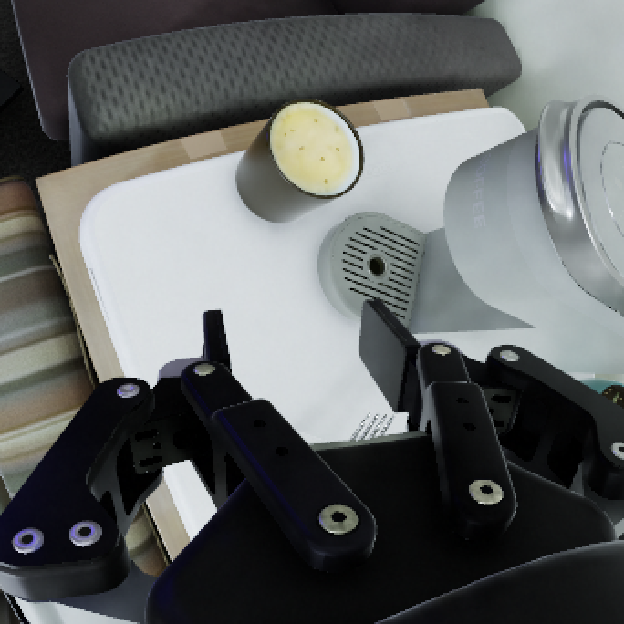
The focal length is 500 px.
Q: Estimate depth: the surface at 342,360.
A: Depth: 496 mm.
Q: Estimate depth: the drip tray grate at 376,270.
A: Depth: 500 mm.
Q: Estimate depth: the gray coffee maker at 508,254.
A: Depth: 272 mm.
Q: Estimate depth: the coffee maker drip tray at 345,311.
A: Depth: 479 mm.
